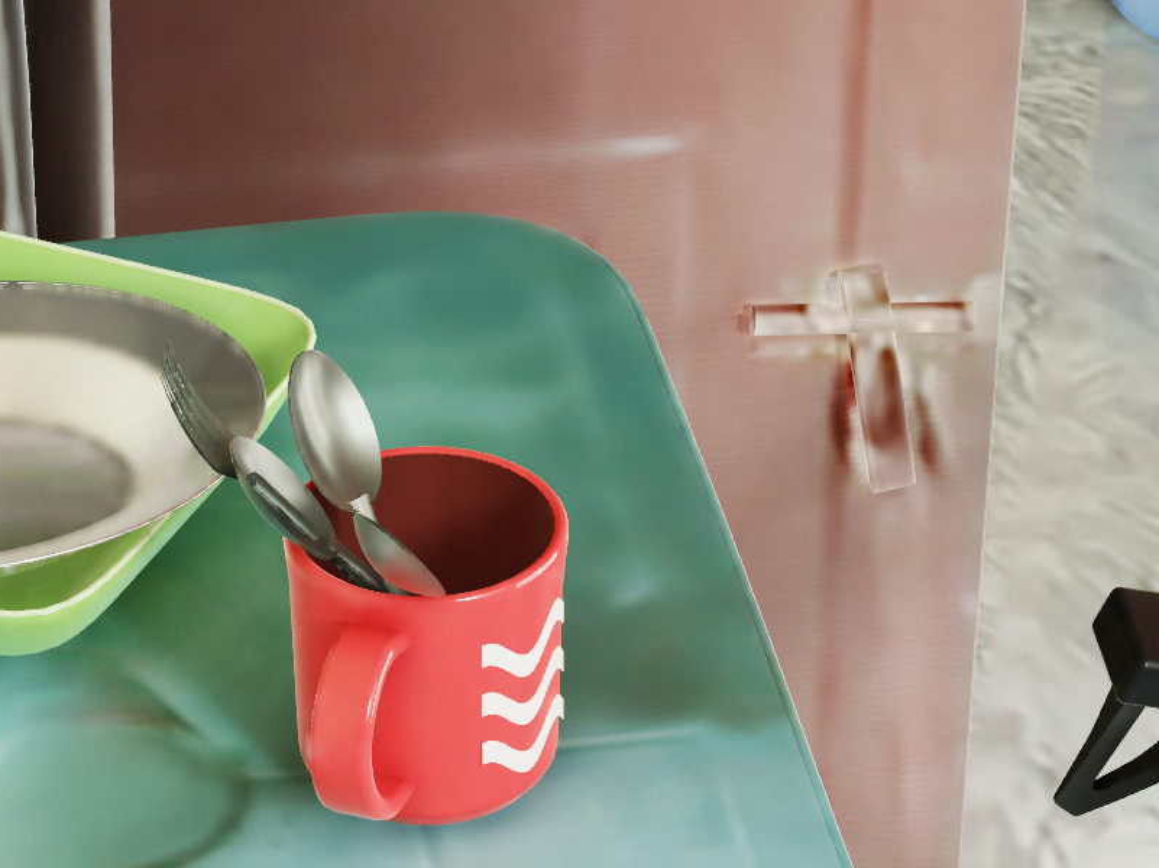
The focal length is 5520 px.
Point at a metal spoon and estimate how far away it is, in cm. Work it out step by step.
Location: (376, 547)
Opposite edges: (353, 520), (428, 595)
Size in the image = sqrt((428 - 353)**2 + (595 - 520)**2) = 106 px
Actual size ~ 3.3 cm
Depth = focal length * actual size / size in the image = 5520 * 3.3 / 106 = 171.8 cm
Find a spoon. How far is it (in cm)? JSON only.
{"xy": [329, 397], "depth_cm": 169.5}
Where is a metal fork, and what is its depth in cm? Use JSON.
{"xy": [217, 454], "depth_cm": 166.2}
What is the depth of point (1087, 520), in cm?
306.4
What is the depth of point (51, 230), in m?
2.317
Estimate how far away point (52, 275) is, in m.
1.921
